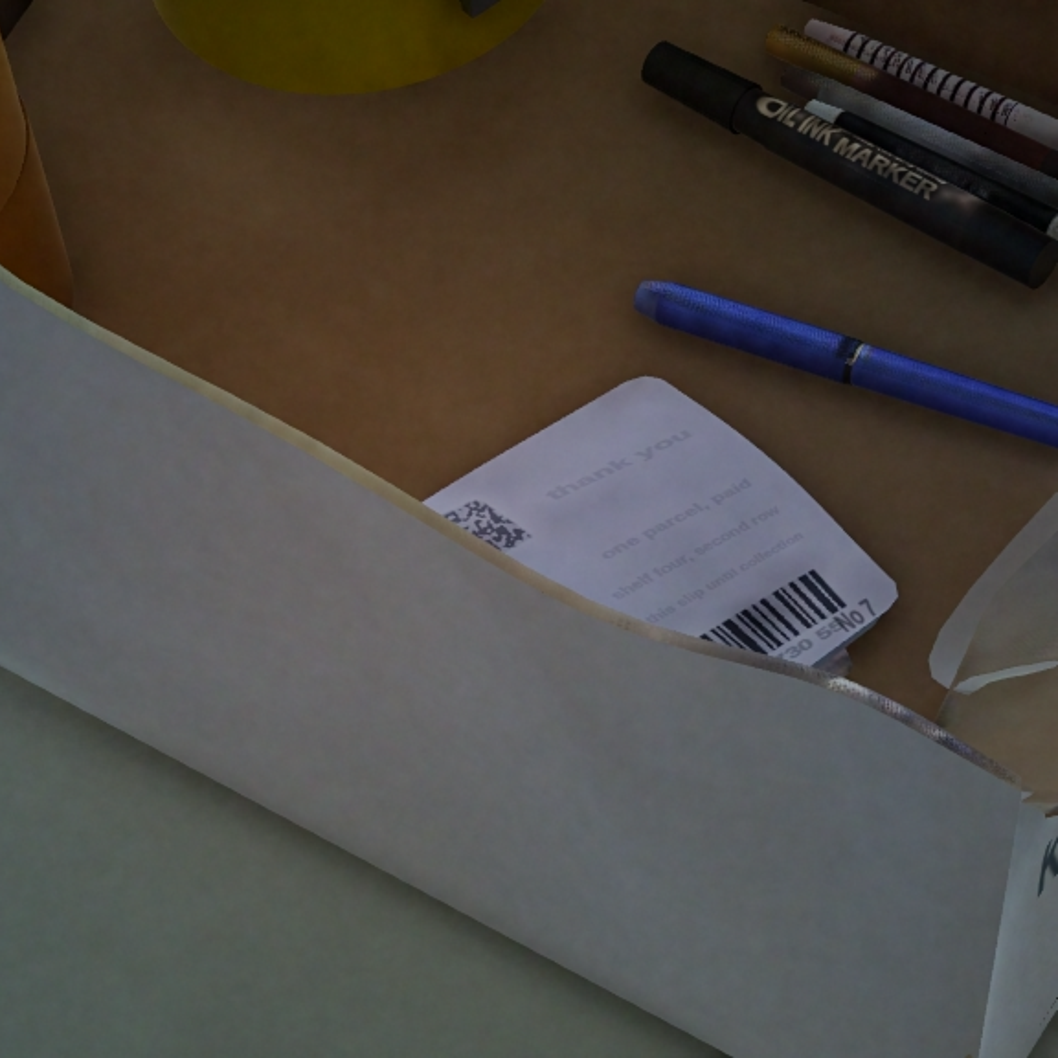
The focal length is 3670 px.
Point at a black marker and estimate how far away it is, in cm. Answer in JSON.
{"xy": [792, 142], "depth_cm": 100.6}
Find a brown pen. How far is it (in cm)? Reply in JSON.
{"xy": [832, 59], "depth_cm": 102.8}
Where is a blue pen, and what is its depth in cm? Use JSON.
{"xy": [922, 384], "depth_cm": 95.5}
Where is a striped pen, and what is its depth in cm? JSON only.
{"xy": [1029, 122], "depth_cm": 100.5}
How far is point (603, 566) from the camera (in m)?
0.933
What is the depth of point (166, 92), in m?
1.071
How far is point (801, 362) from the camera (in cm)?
96.9
